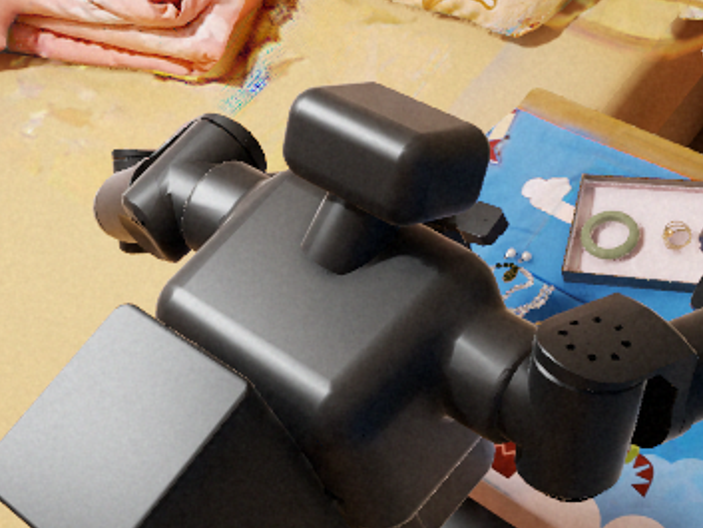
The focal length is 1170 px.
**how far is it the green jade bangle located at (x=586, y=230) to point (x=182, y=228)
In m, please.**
0.80 m

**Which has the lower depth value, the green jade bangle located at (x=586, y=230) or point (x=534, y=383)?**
Point (x=534, y=383)

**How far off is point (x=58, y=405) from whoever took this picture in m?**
0.87 m

